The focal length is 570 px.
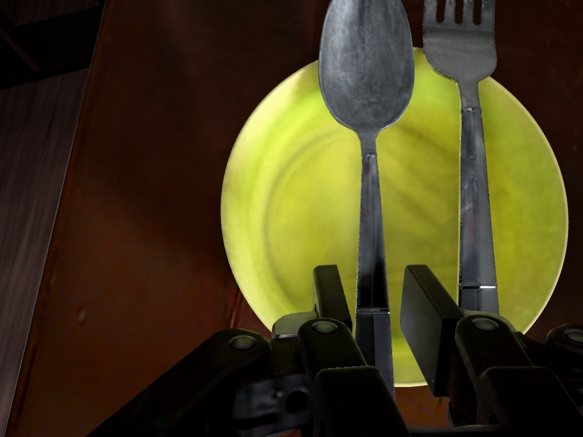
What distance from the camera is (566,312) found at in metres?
0.237

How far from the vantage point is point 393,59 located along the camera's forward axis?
201 millimetres

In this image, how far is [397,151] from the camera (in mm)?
244

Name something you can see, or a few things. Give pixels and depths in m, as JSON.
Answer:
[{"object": "silver spoon", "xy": [365, 102], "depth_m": 0.202}, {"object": "silver fork", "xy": [471, 56], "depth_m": 0.203}]

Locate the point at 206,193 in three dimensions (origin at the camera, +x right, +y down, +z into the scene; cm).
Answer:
(-3.7, -1.1, 24.3)

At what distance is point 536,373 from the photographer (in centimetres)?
10.1

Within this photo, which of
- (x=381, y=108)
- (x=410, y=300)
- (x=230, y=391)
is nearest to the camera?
(x=230, y=391)

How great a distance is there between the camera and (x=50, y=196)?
3.320ft

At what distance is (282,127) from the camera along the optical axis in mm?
219

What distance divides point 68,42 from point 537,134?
910mm

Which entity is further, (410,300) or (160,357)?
(160,357)

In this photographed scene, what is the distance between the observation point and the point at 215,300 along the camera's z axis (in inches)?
9.26

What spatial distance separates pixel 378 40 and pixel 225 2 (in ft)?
0.300

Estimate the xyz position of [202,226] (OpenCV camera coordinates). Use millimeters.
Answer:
(-38, 4, 241)

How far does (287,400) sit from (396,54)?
132mm

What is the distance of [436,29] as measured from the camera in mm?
204

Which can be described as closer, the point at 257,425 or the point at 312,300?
the point at 257,425

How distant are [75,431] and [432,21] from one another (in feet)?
0.685
